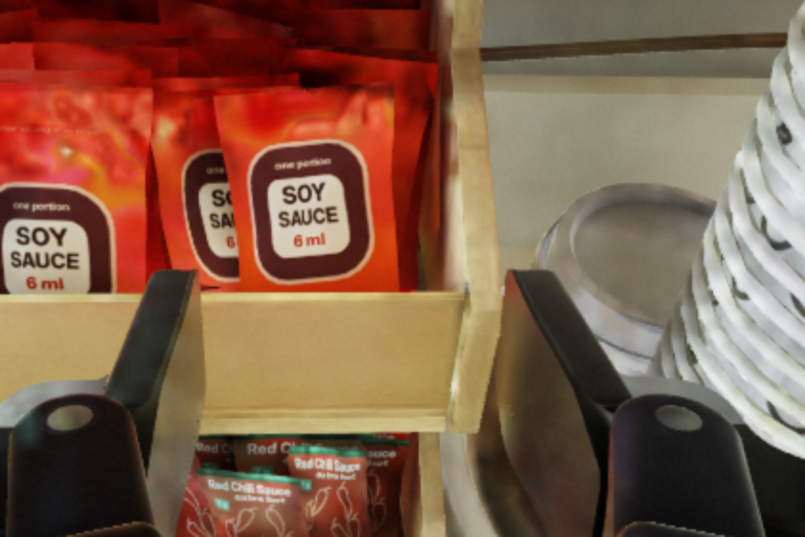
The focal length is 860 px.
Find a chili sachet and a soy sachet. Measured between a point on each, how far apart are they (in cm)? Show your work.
Chili sachet: at (247, 507), depth ≈ 28.7 cm
Soy sachet: at (335, 205), depth ≈ 21.1 cm
Offset in the image plane ≈ 10.1 cm
Depth offset = 28.7 - 21.1 = 7.6 cm
Straight-line distance = sqrt(offset in the image plane^2 + depth offset^2) = sqrt(10.1^2 + 7.6^2) = 12.6 cm
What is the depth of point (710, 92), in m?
0.398
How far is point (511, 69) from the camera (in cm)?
40.8
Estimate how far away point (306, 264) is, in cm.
21.3
